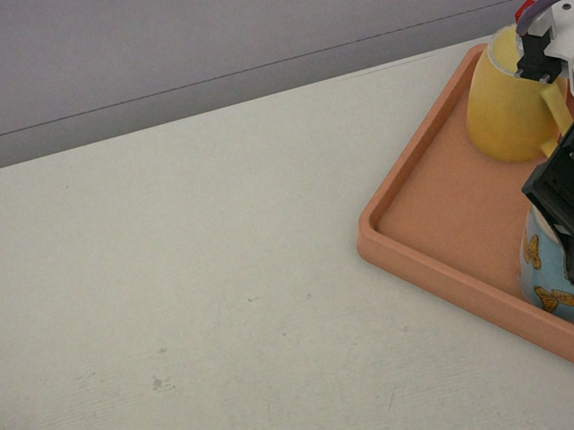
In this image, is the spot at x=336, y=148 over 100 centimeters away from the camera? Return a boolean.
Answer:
False
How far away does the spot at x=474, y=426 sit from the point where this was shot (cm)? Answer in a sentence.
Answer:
From the viewpoint of this photo, the spot at x=474, y=426 is 68.3 centimeters away.
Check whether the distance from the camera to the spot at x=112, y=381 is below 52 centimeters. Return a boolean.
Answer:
False
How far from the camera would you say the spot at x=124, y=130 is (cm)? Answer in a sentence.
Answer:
The camera sees the spot at x=124, y=130 at a depth of 93.4 centimeters.
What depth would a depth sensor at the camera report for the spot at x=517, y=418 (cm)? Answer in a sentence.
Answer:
The distance from the camera to the spot at x=517, y=418 is 68.2 centimeters.
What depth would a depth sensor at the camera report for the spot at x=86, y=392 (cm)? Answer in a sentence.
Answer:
From the viewpoint of this photo, the spot at x=86, y=392 is 74.0 centimeters away.
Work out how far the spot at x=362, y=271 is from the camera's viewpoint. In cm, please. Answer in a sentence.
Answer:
The distance between the camera and the spot at x=362, y=271 comes out to 76.3 centimeters.
